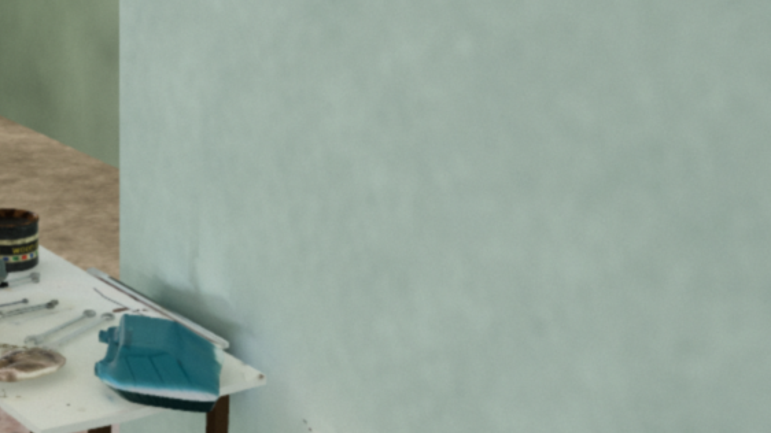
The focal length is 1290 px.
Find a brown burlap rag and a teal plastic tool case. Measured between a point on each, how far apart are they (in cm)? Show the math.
Brown burlap rag: at (4, 369), depth ≈ 258.1 cm
Teal plastic tool case: at (181, 369), depth ≈ 256.0 cm
Gap across the image ≈ 35.6 cm
Depth gap = 258.1 - 256.0 = 2.1 cm
Distance = √(gap across the image² + depth gap²) = √(35.6² + 2.1²) = 35.7 cm
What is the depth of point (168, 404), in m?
2.53
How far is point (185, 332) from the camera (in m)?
2.72
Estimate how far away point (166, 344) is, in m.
2.63
